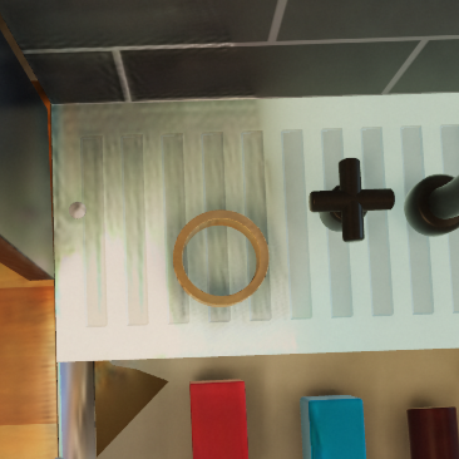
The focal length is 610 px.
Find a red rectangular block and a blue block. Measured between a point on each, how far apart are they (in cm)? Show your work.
Red rectangular block: pixel (217, 419), depth: about 33.0 cm
Blue block: pixel (332, 454), depth: about 32.9 cm
Difference across the image: about 6.4 cm
Depth difference = 33.0 - 32.9 = 0.1 cm
Total distance = sqrt(difference across the image^2 + depth difference^2) = sqrt(6.4^2 + 0.1^2) = 6.4 cm
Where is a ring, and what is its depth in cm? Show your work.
Position in the image: (197, 294)
Opposite edges: (221, 209), (221, 307)
Apparent size = 307 - 209 = 98 px
Actual size: about 4.1 cm
Depth = focal length * actual size / apparent size = 610 * 4.1 / 98 = 25.5 cm
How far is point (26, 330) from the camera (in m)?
0.27
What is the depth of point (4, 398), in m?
0.27
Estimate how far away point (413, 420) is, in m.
0.34
